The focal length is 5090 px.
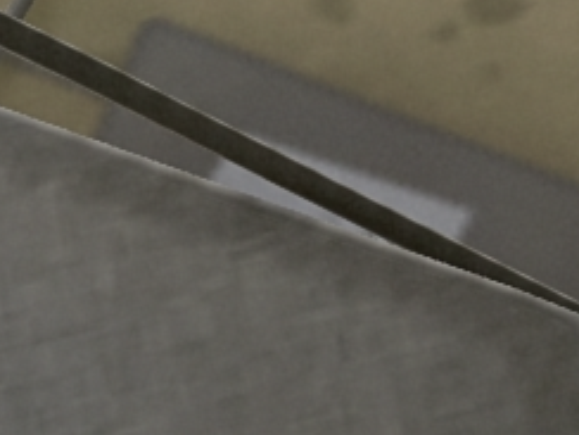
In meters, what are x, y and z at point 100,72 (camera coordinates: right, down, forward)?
(-0.031, -0.024, 0.834)

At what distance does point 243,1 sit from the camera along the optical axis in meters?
0.97

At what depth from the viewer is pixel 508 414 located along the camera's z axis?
0.83m

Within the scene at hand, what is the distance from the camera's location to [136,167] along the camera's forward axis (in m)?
0.87

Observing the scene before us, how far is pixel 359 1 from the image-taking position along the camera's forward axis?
965mm

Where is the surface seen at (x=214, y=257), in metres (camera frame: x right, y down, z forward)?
(-0.013, 0.007, 0.851)

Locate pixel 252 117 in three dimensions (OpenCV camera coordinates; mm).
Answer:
(-7, -19, 958)

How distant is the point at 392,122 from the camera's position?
3.120 ft

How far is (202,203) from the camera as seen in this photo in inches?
33.90

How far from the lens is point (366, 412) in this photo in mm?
831

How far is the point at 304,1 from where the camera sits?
0.97 m

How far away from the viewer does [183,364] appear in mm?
843
